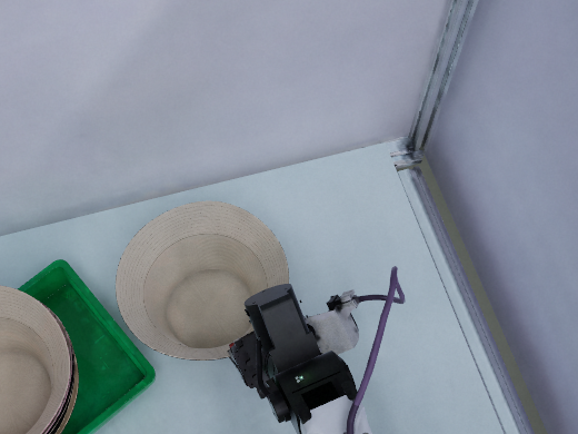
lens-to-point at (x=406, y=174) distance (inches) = 51.8
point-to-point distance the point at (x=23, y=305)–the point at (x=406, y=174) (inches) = 26.3
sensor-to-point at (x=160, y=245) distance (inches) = 44.5
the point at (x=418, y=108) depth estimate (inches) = 49.8
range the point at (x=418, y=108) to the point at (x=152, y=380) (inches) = 24.0
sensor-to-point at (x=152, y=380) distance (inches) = 42.6
